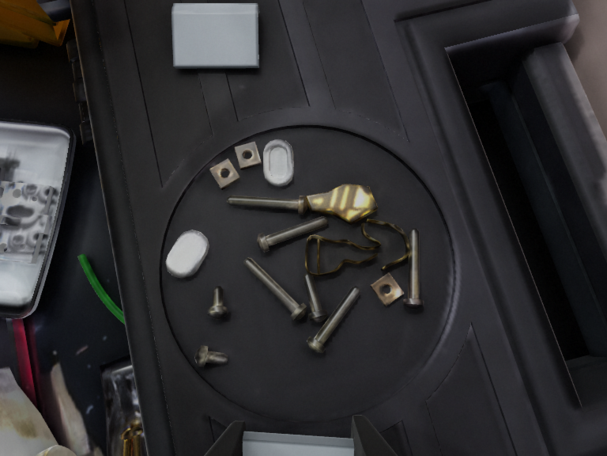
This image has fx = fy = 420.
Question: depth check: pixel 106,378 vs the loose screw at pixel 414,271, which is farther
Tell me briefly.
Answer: Pixel 106,378 is the farther one.

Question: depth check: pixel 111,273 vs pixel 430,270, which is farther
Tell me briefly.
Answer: Pixel 111,273 is the farther one.

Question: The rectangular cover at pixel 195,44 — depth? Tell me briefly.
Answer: 135 millimeters or so.

